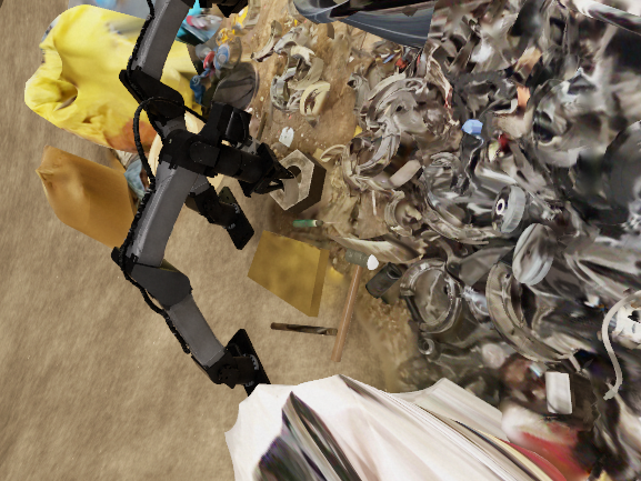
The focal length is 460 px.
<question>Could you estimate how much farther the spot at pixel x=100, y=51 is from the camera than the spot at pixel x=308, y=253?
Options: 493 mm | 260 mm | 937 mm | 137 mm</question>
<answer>260 mm</answer>
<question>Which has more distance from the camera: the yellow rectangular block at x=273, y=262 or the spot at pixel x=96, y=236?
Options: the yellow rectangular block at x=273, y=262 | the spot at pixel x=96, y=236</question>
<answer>the spot at pixel x=96, y=236</answer>
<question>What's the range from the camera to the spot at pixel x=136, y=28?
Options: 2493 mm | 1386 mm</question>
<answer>1386 mm</answer>
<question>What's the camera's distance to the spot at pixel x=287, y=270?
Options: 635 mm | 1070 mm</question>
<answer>1070 mm</answer>
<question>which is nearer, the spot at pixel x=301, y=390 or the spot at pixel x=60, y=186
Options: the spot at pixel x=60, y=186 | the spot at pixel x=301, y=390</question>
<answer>the spot at pixel x=301, y=390</answer>
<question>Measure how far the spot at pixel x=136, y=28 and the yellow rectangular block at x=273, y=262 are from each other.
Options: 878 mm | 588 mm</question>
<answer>878 mm</answer>
